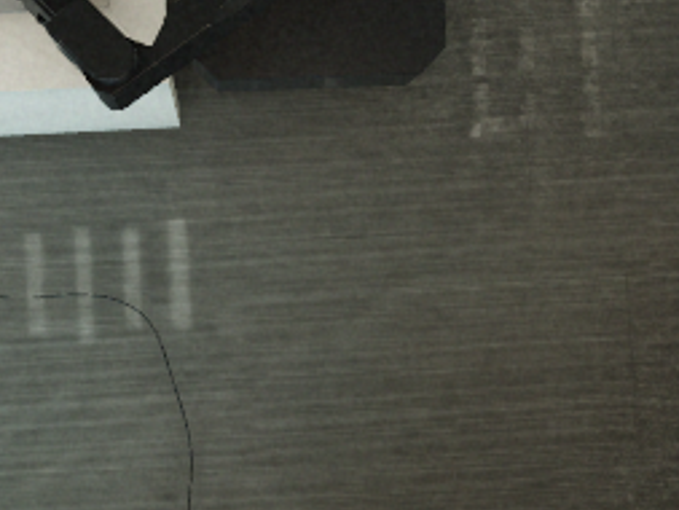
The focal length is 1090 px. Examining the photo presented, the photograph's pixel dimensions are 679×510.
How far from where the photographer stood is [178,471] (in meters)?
2.81

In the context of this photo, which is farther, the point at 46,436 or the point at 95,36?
the point at 46,436

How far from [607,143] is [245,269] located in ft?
3.26

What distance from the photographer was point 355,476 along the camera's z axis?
2.87 metres

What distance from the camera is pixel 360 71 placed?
260.6 centimetres

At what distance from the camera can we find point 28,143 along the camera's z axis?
2755 mm

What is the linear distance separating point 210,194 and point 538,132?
0.86m

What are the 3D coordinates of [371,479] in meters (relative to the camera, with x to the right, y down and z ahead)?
(0.078, 0.577, 2.874)

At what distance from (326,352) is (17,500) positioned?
2.900ft

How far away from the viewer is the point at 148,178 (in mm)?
2794

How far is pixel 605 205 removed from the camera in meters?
2.94

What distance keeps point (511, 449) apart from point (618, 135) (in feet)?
2.82

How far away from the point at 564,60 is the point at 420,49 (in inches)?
19.34

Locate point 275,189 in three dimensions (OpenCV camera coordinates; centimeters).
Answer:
(-16.9, -17.1, 283.3)

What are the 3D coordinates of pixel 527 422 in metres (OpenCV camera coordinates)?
(0.476, 0.431, 2.920)

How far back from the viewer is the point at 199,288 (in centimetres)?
281.4

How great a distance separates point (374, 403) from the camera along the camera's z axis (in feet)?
9.42

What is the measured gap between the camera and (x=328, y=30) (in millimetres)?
2595

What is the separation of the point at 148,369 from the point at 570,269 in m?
1.12
